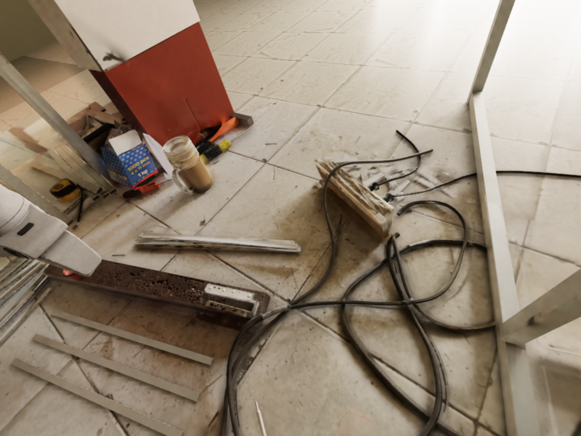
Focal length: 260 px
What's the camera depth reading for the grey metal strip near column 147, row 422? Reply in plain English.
Relative to the camera, the grey metal strip near column 147, row 422 sits at a depth of 417 mm.
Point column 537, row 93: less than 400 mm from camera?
No.
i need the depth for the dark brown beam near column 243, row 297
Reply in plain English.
The scene depth at the dark brown beam near column 243, row 297 is 484 mm.
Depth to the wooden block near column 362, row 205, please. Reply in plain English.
The distance between the camera and the wooden block near column 362, row 205 comes out to 518 mm.
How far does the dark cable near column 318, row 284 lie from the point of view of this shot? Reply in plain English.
The distance between the camera and the dark cable near column 318, row 284 comes out to 497 mm.
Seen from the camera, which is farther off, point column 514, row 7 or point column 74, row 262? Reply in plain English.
Checking point column 514, row 7 against point column 74, row 262, the farther from the camera turns out to be point column 514, row 7.
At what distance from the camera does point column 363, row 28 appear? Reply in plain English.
Point column 363, row 28 appears at a camera distance of 1267 mm.
